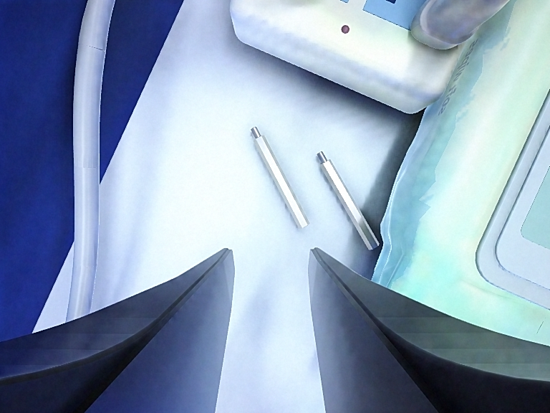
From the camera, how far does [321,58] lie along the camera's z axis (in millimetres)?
140

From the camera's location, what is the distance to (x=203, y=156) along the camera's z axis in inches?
6.53

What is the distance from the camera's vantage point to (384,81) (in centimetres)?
13.8

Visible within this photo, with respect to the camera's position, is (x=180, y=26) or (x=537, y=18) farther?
(x=180, y=26)

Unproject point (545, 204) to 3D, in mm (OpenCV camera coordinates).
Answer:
(88, -1, 117)

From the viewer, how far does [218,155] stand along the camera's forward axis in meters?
0.17

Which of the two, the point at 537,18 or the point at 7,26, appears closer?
the point at 7,26

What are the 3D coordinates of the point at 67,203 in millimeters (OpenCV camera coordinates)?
(-85, -1, 148)

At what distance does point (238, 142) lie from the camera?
0.544ft

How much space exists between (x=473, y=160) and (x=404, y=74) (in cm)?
4.1

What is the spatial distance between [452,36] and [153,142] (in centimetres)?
12.8

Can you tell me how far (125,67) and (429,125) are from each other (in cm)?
12.1

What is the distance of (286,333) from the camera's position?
0.17 m

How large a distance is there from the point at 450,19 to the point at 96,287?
7.05 inches

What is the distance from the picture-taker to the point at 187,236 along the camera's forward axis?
0.17m

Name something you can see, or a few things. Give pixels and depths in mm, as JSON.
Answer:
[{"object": "metal spacer", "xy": [278, 178], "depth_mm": 161}]

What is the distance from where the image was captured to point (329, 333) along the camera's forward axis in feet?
0.26

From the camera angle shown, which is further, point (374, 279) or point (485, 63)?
point (374, 279)
